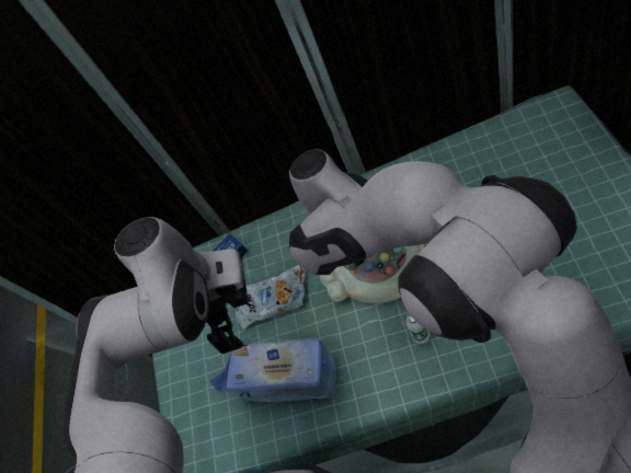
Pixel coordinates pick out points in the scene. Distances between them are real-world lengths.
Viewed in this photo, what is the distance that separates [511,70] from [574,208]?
510 millimetres

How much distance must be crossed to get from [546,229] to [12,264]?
4.367ft

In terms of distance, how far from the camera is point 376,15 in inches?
62.18

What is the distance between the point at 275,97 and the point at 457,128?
0.592m

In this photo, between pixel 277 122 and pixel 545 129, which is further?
pixel 277 122

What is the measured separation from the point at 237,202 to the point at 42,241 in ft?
2.093

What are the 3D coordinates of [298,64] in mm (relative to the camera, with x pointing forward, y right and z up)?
(1707, -47, 477)

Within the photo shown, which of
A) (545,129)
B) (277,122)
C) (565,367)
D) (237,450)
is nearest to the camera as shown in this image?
(565,367)

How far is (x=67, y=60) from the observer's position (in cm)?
138.3

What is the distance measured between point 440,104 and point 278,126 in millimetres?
487

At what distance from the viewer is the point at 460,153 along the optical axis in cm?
152.9

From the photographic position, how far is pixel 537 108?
152.8 centimetres

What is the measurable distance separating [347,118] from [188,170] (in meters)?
0.518

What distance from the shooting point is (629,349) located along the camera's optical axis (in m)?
1.249

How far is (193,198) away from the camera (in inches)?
74.16

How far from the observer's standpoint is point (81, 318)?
827mm

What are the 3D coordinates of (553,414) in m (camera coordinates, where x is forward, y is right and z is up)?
(0.715, 0.271, -0.202)

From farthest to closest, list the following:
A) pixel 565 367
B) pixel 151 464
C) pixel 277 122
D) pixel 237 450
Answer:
1. pixel 277 122
2. pixel 237 450
3. pixel 565 367
4. pixel 151 464

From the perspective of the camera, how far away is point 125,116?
1559mm

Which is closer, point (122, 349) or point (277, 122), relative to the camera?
point (122, 349)

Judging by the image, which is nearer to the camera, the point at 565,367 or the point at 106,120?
the point at 565,367

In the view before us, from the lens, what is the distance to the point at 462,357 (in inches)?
50.62

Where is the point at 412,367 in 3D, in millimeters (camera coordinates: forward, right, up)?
(1306, 203, -275)
